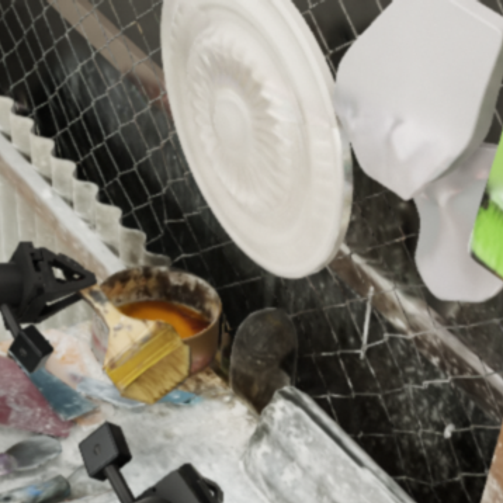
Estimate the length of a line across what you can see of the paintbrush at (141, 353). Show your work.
Real size: about 16.3 cm
Edge pixels: (92, 285), (169, 391)
Size in the image = sqrt((169 - 92)^2 + (391 - 285)^2) = 131 px
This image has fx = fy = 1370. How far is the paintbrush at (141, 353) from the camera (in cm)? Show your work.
Distance = focal length * real size / size in the image = 1370 * 16.3 / 131 = 170.5 cm
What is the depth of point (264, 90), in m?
1.617
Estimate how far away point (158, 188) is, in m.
2.615
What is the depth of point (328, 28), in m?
2.011
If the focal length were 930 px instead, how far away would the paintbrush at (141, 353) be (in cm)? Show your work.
Distance = focal length * real size / size in the image = 930 * 16.3 / 131 = 115.7 cm
